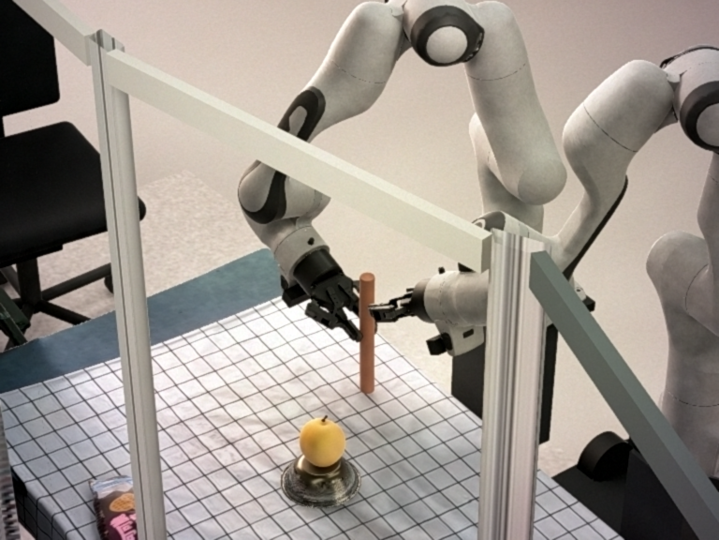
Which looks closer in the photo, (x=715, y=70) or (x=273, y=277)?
(x=715, y=70)

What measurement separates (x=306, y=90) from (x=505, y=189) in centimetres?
44.3

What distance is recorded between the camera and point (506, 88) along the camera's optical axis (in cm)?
294.0

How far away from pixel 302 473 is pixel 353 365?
1.155 feet

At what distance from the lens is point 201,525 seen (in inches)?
110.15

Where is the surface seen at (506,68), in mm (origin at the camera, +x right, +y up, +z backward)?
(246, 335, -2918)

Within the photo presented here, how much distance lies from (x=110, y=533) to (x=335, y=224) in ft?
6.843

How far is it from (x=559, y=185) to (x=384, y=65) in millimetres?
377

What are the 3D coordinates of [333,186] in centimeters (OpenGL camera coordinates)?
(-2.4, 7.7, -160.5)

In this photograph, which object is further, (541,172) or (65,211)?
(65,211)

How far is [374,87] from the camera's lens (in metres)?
2.901

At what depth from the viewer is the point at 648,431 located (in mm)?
1297

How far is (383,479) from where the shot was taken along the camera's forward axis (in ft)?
9.483

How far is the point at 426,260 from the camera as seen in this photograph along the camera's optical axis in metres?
4.594

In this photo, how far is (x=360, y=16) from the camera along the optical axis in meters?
2.855

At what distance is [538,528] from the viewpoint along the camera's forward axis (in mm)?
2795

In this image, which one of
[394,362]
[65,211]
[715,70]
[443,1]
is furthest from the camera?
[65,211]
